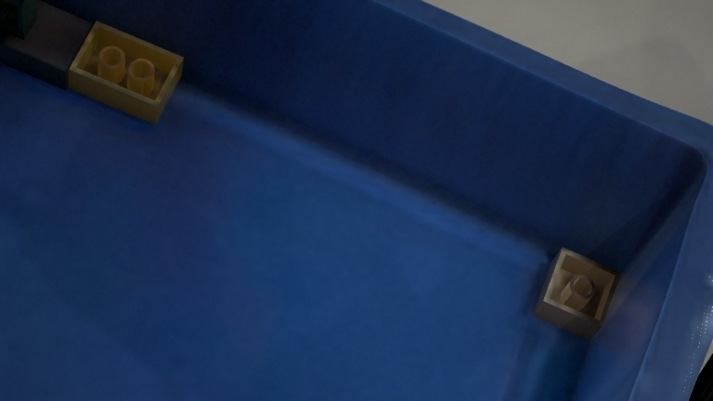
the brown toy brick at <570, 301> observed depth: 44 cm.
the yellow toy brick at <126, 80> observed depth: 45 cm.
the dark grey toy brick at <50, 36> observed depth: 45 cm.
the surface at <322, 307> observed depth: 44 cm.
the surface at <171, 118> observed depth: 45 cm.
